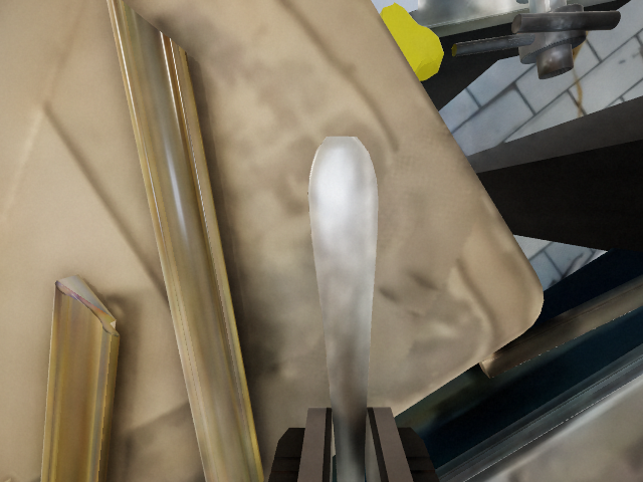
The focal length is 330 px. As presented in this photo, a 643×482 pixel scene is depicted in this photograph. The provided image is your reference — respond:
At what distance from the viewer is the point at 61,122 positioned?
0.463 feet

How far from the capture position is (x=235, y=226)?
0.472 feet

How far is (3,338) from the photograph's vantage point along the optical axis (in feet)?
0.502

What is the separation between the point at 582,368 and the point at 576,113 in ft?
3.901

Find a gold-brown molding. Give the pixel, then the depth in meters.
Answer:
(76, 427), 0.148 meters

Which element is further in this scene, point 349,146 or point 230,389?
point 230,389

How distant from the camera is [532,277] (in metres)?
0.142

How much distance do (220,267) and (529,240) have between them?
124.8cm

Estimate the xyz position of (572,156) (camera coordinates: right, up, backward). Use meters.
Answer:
(0.286, 0.097, -0.363)

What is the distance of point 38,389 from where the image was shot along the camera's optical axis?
0.510ft

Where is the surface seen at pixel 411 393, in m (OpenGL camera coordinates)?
(0.042, -0.071, -0.150)

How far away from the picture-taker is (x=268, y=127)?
13.9 cm

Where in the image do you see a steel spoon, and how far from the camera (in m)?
[348, 183], 0.085 m

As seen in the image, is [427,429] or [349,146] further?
[427,429]

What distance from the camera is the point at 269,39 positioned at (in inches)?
5.30

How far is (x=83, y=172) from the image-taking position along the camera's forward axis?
0.143 m

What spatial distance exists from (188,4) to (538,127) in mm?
1246

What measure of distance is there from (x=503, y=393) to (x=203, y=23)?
0.291 m

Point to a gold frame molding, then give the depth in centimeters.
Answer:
(203, 310), 14.0 centimeters

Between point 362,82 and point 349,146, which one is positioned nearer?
point 349,146
